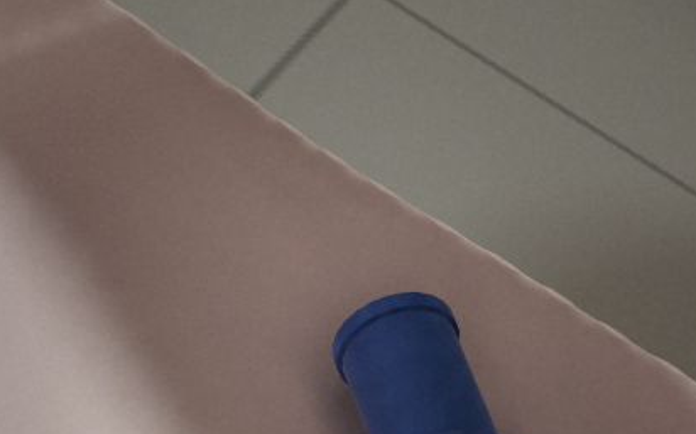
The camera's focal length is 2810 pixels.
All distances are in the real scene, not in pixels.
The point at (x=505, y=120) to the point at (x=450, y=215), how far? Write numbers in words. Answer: Fourteen centimetres
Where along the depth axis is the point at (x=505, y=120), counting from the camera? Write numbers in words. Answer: One hundred ninety-nine centimetres
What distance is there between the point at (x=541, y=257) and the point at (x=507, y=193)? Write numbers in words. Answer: Six centimetres
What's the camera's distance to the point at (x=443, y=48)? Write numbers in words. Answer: Two hundred three centimetres
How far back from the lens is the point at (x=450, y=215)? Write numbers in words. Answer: One hundred eighty-eight centimetres
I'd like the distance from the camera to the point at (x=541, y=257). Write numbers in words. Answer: One hundred eighty-eight centimetres
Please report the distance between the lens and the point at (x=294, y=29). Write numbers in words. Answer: One hundred ninety-seven centimetres
